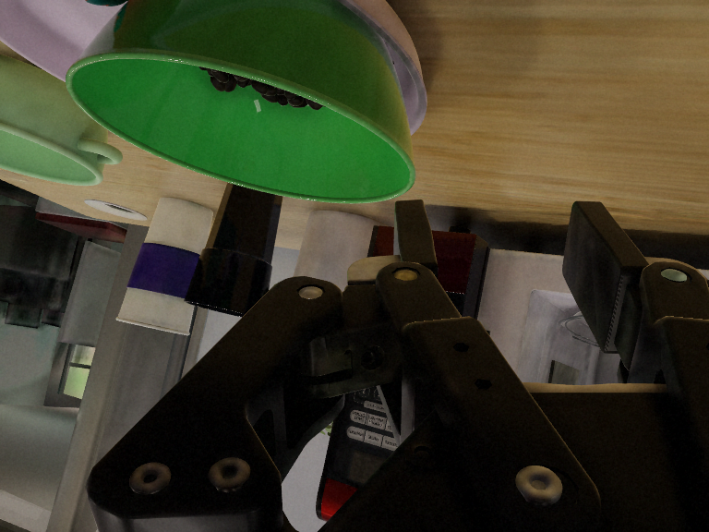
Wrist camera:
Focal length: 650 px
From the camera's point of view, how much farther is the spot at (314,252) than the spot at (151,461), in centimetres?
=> About 58.8 cm further away.
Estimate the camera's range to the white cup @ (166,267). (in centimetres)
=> I'd say 77.6 cm.
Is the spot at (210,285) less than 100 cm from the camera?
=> yes
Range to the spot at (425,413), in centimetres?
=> Somewhere near 10.7 cm.
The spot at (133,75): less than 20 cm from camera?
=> no
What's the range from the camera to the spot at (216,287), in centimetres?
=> Roughly 58.7 cm from the viewpoint.
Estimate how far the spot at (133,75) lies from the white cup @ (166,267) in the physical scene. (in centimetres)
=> My estimate is 47.9 cm.
